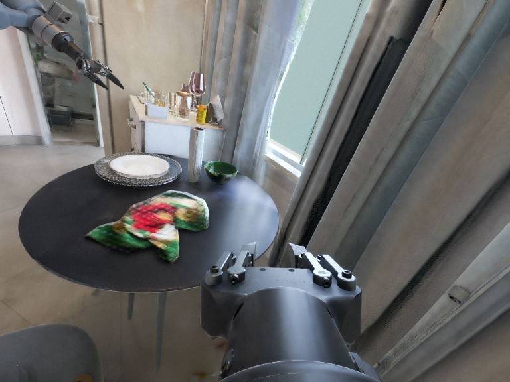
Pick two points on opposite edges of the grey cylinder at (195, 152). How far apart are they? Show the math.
Real size: about 20.8 cm
Endpoints: (193, 182), (197, 127)
Size in the image = sqrt((197 - 193)^2 + (182 - 127)^2) = 55 px
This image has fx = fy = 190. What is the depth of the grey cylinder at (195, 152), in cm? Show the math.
Depth = focal length * real size / size in the image = 190 * 20.8 / 55 = 71.9 cm
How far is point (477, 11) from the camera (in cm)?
29.8
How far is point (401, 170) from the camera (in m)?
0.426
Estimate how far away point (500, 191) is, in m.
0.277
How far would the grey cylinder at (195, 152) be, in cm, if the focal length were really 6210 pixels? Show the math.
Depth = focal length * real size / size in the image = 6210 * 20.8 / 55 = 2348.5 cm
